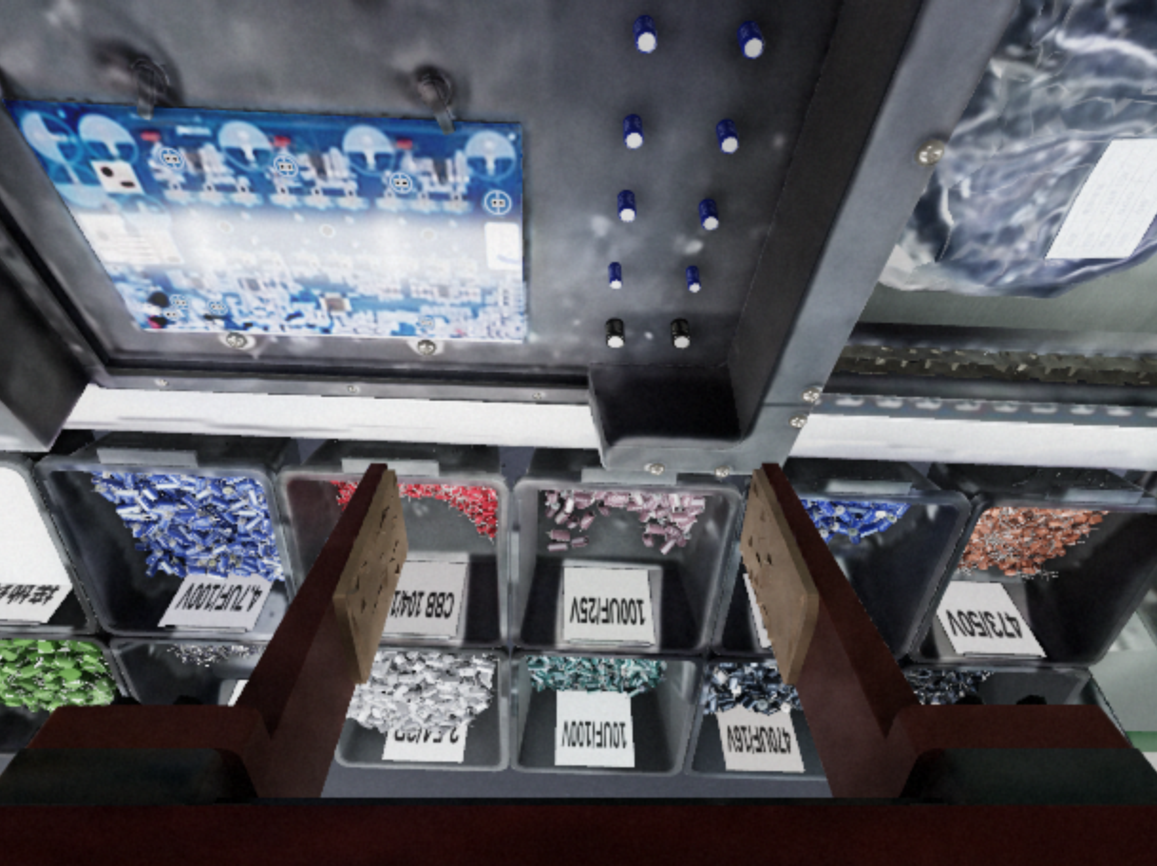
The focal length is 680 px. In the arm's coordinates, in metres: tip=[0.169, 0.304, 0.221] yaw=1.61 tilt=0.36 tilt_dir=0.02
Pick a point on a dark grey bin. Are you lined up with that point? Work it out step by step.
Dark grey bin: at (559, 741)
Where the gripper would land: (575, 174)
Gap right in the image ≈ -0.008 m
Gap up in the image ≈ -0.380 m
Image right, in the arm's axes = (cos(yaw), sin(yaw)) = (cos(1.61), sin(1.61)) = (-0.039, 0.999)
Image up, in the arm's axes = (-sin(yaw), cos(yaw)) = (-0.999, -0.039)
Move = gap right × image right + gap up × image up = -0.008 × (-0.039, 0.999) + (-0.380) × (-0.999, -0.039) = (0.380, 0.007) m
Goal = tip + move = (0.169, 0.304) + (0.380, 0.007) = (0.549, 0.311) m
Distance to move = √(0.380² + 0.007²) = 0.380 m
Lined up (within 0.02 m)? 0.380 ≥ 0.02, so no
